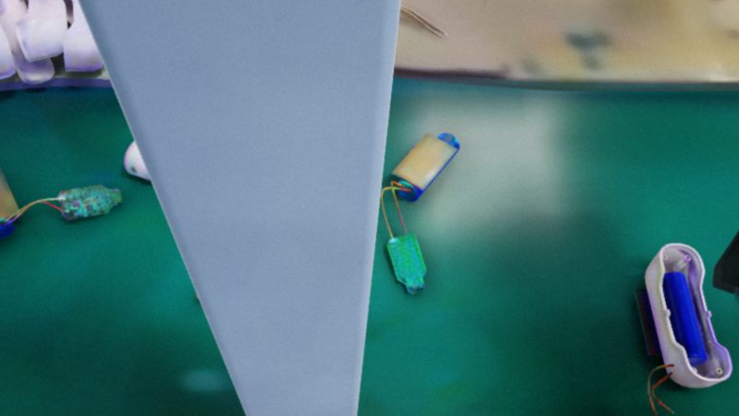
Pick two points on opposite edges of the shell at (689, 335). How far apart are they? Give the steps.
True span ~ 9.4 cm
Opposite edges: (664, 246), (705, 387)
Span in the image = sqrt((705 - 664)**2 + (387 - 246)**2) = 147 px
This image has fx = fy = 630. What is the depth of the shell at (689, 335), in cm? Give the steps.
Distance = focal length * true span / span in the image = 630 * 9.4 / 147 = 40.3 cm
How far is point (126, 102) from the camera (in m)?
0.077
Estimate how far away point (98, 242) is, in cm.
44.0
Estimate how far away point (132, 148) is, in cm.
44.6
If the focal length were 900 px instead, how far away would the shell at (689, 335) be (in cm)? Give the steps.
Distance = focal length * true span / span in the image = 900 * 9.4 / 147 = 57.6 cm
